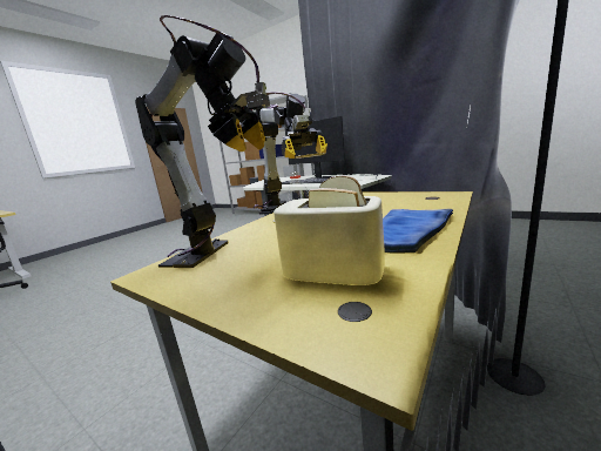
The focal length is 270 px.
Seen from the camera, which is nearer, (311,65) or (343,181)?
(343,181)

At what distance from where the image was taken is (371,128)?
2.001 metres

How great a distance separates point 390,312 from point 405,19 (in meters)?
1.789

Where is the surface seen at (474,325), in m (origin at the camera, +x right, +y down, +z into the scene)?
(0.937, 0.539, 1.476)

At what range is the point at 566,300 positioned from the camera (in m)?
1.599

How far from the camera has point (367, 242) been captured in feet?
1.697

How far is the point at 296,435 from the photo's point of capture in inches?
40.13

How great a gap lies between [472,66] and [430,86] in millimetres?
244

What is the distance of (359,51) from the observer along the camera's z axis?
185.5cm

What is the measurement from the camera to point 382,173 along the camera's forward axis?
84.15 inches

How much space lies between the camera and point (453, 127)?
1530 mm

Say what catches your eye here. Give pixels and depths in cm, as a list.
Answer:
- blue towel [413, 223]: 82.2 cm
- white toaster [353, 251]: 52.7 cm
- bread slice [333, 200]: 54.4 cm

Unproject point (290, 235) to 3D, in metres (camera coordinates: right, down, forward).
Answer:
(-0.021, 0.021, 0.568)

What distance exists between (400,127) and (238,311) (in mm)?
1735

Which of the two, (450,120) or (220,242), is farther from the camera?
(450,120)

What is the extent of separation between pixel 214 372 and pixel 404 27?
2.150 metres

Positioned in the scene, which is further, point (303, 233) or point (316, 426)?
point (316, 426)

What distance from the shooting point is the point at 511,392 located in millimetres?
1085
